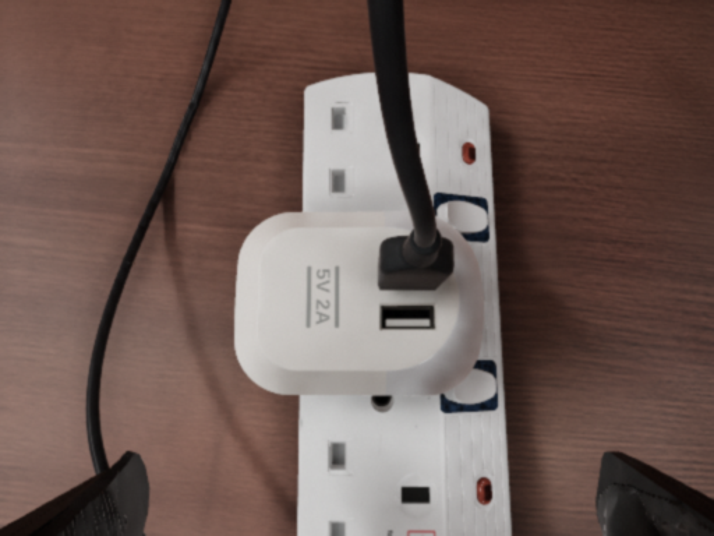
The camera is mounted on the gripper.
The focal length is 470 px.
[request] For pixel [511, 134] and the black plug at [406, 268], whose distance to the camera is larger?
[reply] pixel [511, 134]
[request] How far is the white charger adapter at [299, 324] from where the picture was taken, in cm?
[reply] 11.5
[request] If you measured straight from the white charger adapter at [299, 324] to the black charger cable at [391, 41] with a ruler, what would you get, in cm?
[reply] 7.9
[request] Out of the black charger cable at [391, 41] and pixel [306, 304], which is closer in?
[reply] black charger cable at [391, 41]
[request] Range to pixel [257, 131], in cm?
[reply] 18.8
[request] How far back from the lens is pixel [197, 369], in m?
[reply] 0.173
